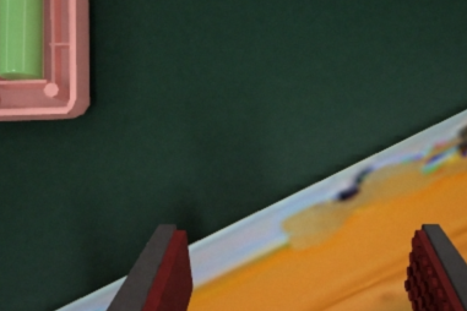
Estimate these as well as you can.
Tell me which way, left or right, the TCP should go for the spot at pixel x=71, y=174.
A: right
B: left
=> B
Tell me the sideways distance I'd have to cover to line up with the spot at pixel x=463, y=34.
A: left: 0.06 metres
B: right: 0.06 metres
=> B
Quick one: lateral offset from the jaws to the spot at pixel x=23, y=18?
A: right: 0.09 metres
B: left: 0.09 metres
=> B
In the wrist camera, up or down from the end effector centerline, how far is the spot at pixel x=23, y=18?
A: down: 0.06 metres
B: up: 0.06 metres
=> B
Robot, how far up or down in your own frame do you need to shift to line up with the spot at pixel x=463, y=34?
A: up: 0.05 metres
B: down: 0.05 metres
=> A
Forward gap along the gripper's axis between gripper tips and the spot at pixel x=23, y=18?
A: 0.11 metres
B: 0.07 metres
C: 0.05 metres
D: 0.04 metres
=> C
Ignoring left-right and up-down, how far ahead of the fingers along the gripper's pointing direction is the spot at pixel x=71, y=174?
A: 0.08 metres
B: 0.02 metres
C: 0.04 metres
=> C
